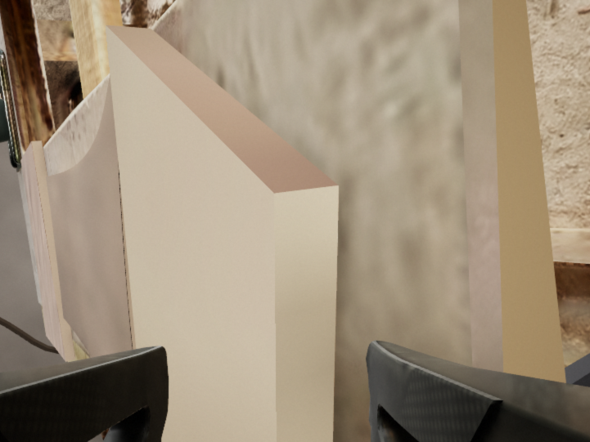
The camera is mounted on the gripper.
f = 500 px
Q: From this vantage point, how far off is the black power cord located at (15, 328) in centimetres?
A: 62.3
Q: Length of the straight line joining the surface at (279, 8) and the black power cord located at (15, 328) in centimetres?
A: 64.0
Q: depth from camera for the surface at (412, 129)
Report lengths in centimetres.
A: 9.2
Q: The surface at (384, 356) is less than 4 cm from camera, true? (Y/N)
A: N
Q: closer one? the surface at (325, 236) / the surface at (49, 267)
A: surface at (325, 236)
